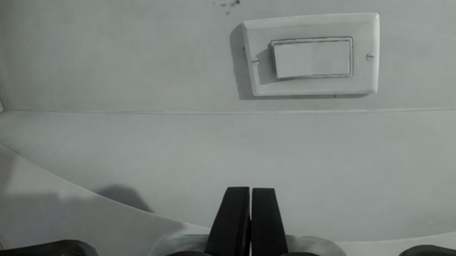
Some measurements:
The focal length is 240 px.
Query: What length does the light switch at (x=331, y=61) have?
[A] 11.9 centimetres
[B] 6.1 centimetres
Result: [B]
